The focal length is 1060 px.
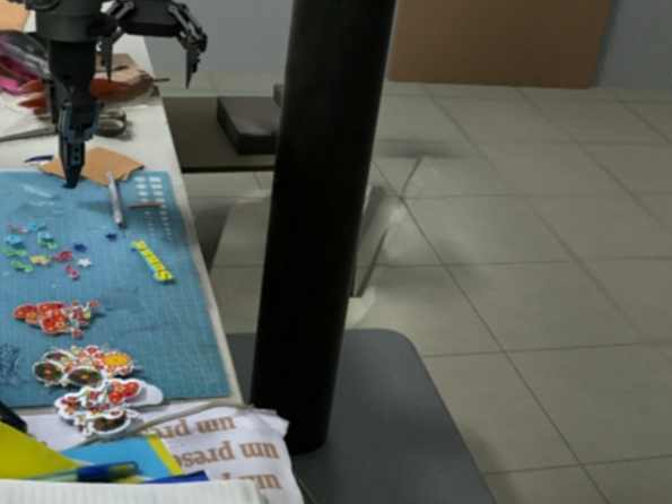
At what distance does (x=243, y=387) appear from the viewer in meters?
1.75

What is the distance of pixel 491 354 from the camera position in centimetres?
239.2

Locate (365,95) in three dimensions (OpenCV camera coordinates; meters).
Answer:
(0.037, -0.198, 1.346)

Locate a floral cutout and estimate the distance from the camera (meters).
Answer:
(112, 358), 0.946 meters

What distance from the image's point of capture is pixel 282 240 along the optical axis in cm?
145.0

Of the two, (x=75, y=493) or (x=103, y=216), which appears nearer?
(x=75, y=493)

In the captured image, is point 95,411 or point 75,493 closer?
point 75,493

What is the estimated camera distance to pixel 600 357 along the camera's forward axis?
2437 millimetres

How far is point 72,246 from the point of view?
1117 millimetres

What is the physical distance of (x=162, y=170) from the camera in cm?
130.9

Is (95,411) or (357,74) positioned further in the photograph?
(357,74)

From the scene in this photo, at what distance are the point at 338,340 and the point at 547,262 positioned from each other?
1387 mm

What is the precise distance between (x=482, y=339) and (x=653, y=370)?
0.40m

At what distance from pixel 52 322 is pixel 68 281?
8.0cm

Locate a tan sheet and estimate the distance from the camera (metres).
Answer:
(115, 163), 1.294 metres

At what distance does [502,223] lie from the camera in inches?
117.58

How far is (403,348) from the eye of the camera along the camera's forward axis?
1909 mm

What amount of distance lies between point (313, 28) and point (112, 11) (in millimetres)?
241

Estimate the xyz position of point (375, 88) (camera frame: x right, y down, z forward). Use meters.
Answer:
(0.051, -0.209, 1.356)
